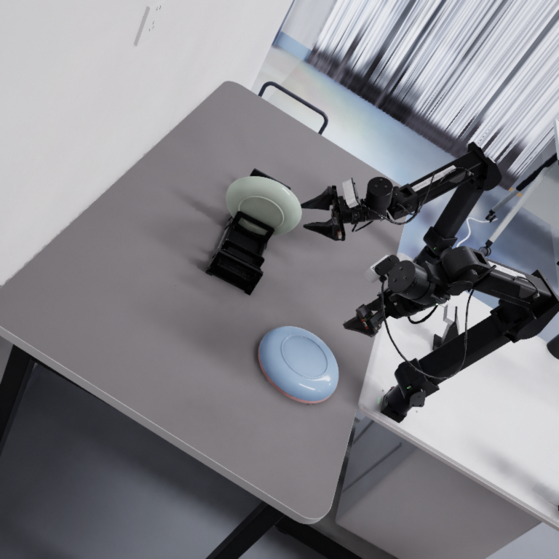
Ranking the trolley and the green plate at <249, 199> by depth, the farther comes out as the trolley.
The blue plate at <295, 375> has a width of 0.6 feet.
